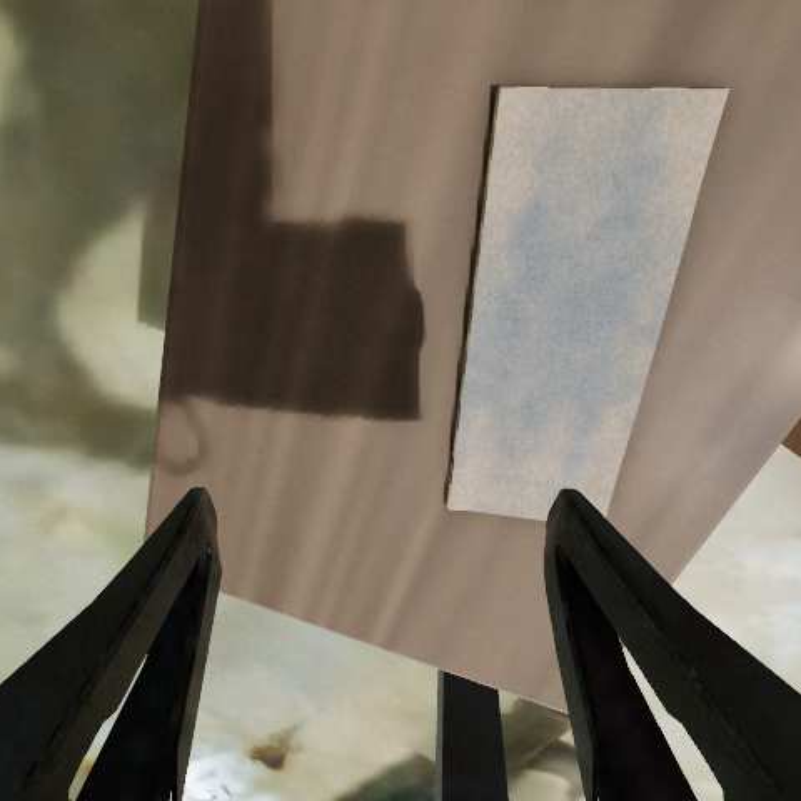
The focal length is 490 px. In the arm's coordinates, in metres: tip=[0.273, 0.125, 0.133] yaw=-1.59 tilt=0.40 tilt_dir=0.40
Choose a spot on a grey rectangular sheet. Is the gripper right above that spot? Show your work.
Grey rectangular sheet: pixel (606, 237)
Going straight down, the gripper lands at: (408, 377)
Error right in the picture ~ 0.062 m
Error up in the picture ~ 0.053 m
Picture right, in the arm's axes = (cos(yaw), sin(yaw)) = (cos(-1.59), sin(-1.59)) = (-0.019, -1.000)
Picture up, in the arm's axes = (-sin(yaw), cos(yaw)) = (1.000, -0.019)
Move = error right * picture right + error up * picture up = 0.062 * (-0.019, -1.000) + 0.053 * (1.000, -0.019) = (0.052, -0.063) m
Target = tip + move = (0.273, 0.125) + (0.052, -0.063) = (0.325, 0.062) m
Length of the move = sqrt(0.052**2 + (-0.063)**2) = 0.082 m
Lined up (within 0.02 m)? 0.082 >= 0.02, so no
